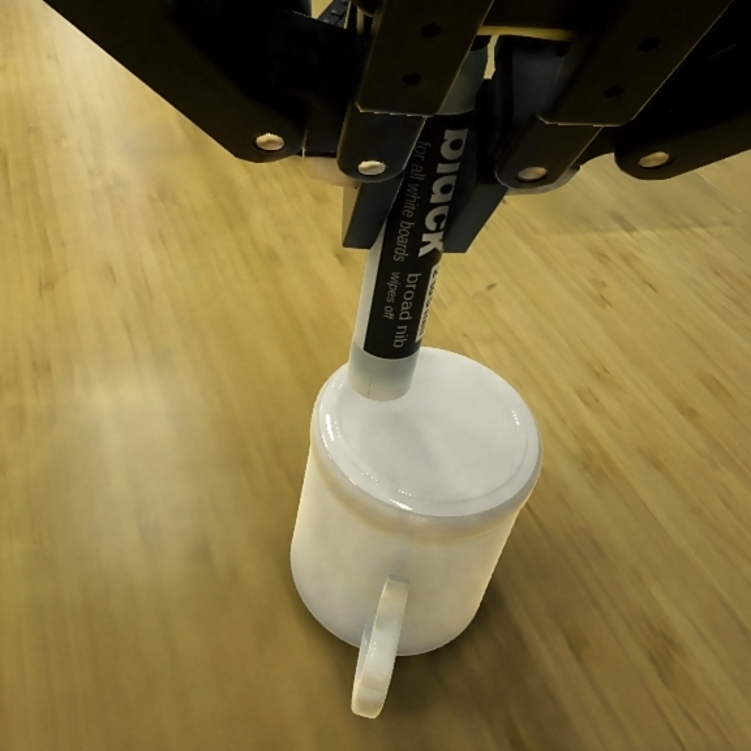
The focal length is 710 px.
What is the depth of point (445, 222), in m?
0.15
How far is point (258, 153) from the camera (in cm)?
11.9
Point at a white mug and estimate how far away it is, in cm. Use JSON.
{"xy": [367, 503], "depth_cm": 18.9}
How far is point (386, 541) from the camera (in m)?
0.20
